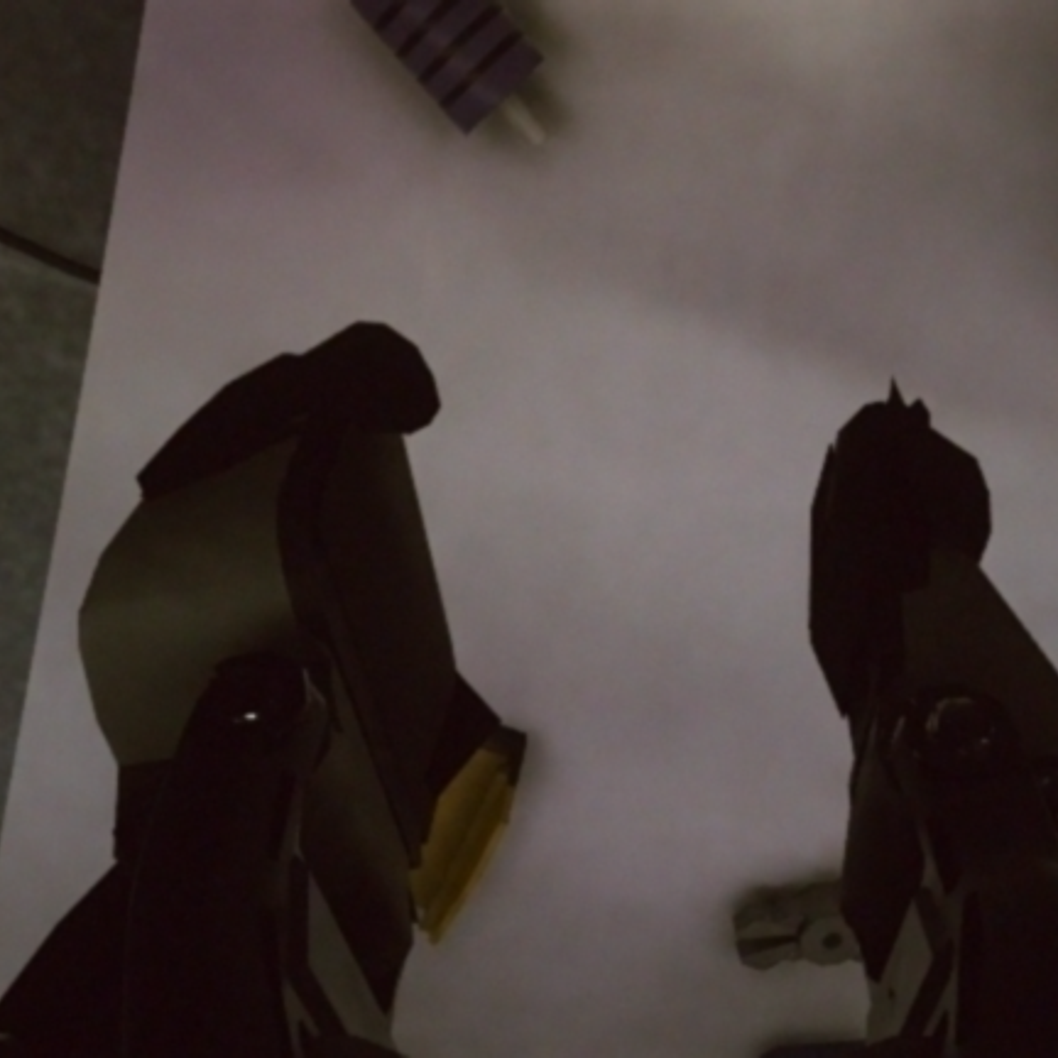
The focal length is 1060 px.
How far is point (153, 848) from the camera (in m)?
0.071
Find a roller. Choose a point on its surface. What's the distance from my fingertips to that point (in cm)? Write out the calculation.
Where the fingertips would meet: pixel (629, 454), depth ≈ 13.2 cm
Roller: pixel (446, 40), depth ≈ 20.1 cm
Forward = object depth - fingertip depth = 20.1 - 13.2 = 6.9 cm
Right of the fingertips ≈ -3.3 cm
Down from the fingertips ≈ -8.3 cm
Straight-line distance = √(forward² + right² + down²) = √(6.9² + (-3.3)² + (-8.3)²) = 11.3 cm
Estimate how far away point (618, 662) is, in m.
0.281
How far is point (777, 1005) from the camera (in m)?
0.333
